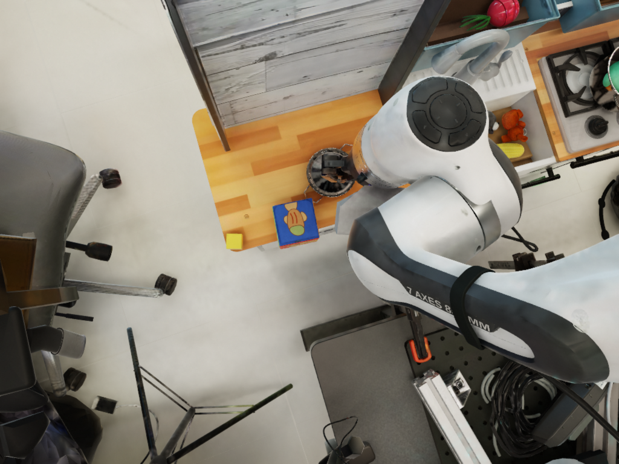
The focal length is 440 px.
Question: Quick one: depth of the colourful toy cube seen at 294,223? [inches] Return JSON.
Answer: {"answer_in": 31.4}

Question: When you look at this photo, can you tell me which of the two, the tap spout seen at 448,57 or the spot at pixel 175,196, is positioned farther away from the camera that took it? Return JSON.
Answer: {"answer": "spot at pixel 175,196"}

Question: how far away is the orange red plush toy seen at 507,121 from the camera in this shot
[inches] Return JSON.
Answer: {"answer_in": 39.0}

